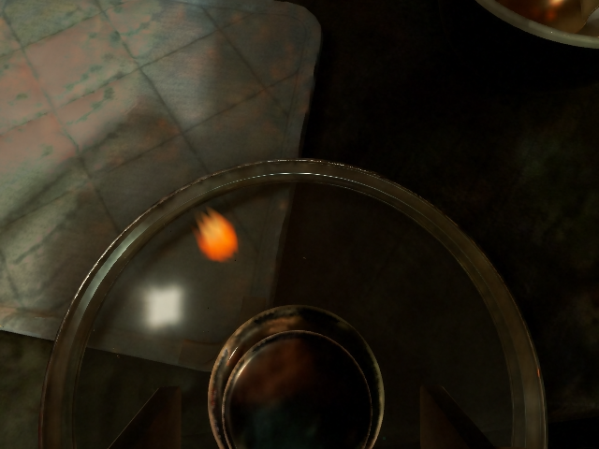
Query: Side of the spot at pixel x=587, y=320 with respect to the end effector: left or right?
Result: right
Query: Need to align with the spot at pixel x=434, y=142: what's my horizontal and vertical correction, in meters? Roughly is fine.
Result: 0.07 m right, 0.10 m up
Query: Check the distance from my fingertips to the spot at pixel x=477, y=44. Give it in meters. Roughly is fine.
Result: 0.16 m
Query: How far does the hand need to go straight ahead to be even with the spot at pixel x=434, y=142, in meters? Roughly is fine.
Result: 0.08 m
